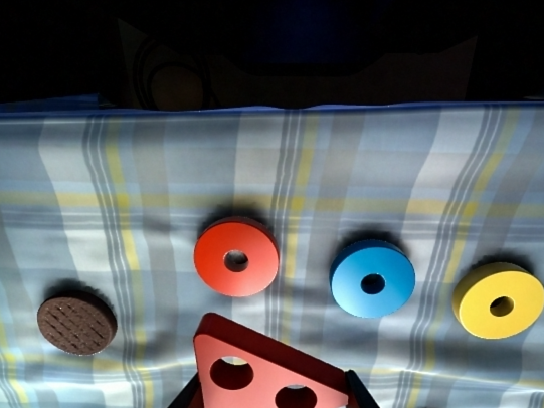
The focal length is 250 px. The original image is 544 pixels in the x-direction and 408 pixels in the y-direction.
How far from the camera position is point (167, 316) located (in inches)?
6.28

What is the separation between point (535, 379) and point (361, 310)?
12.4 centimetres

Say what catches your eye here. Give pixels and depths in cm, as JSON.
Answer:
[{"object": "dark brown cookie", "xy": [69, 320], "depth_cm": 15.7}, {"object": "red triangle", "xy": [232, 391], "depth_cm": 7.8}, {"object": "red disc", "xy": [222, 277], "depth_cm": 13.8}, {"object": "blue disc", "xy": [371, 251], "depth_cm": 12.7}, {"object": "yellow disc", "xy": [520, 303], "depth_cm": 12.9}]

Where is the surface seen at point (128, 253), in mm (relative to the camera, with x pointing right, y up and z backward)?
(-79, -28, -147)

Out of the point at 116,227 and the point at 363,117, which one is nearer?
the point at 363,117

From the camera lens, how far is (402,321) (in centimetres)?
14.8

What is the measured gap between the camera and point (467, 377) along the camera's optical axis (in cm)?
15.2

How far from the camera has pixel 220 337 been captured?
7.3 centimetres

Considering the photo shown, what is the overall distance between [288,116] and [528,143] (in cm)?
11.3

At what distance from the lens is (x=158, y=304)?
0.159 metres

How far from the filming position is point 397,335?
152 millimetres

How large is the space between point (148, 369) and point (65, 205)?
0.373 ft

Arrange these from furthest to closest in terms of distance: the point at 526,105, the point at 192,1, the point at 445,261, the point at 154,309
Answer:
the point at 192,1 → the point at 154,309 → the point at 445,261 → the point at 526,105

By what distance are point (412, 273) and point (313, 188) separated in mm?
69

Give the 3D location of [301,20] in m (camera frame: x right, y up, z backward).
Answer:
(0.069, 0.422, -0.573)

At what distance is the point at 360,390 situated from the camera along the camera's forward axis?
0.071 metres

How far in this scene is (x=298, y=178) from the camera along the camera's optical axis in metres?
0.126

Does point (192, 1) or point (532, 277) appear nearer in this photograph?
point (532, 277)
